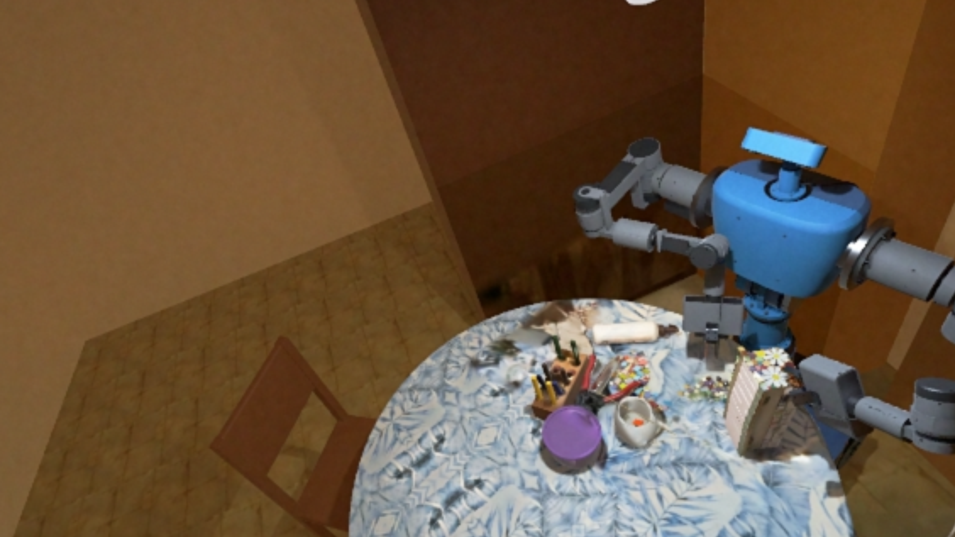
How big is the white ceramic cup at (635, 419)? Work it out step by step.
Physical span ≈ 10.8 cm
Opposite edges: (619, 436), (650, 405)
Span in the image = √((650 - 619)² + (436 - 405)²) = 44 px
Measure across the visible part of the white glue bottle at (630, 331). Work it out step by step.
Physical span ≈ 18.3 cm
Opposite edges: (592, 334), (658, 330)
Span in the image = √((658 - 592)² + (334 - 330)²) = 66 px
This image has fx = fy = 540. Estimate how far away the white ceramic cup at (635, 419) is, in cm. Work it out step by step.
Distance from the camera = focal length · physical span / span in the image = 540 · 10.8 / 44 = 132.5 cm
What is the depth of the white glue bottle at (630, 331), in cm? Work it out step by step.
Distance from the camera = focal length · physical span / span in the image = 540 · 18.3 / 66 = 149.7 cm
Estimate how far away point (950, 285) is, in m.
1.013
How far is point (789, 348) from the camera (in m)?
1.544
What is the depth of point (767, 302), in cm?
140.0
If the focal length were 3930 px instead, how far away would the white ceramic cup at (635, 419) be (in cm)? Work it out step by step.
Distance from the camera = focal length · physical span / span in the image = 3930 · 10.8 / 44 = 964.6 cm
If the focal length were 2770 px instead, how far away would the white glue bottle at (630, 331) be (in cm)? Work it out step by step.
Distance from the camera = focal length · physical span / span in the image = 2770 · 18.3 / 66 = 768.0 cm
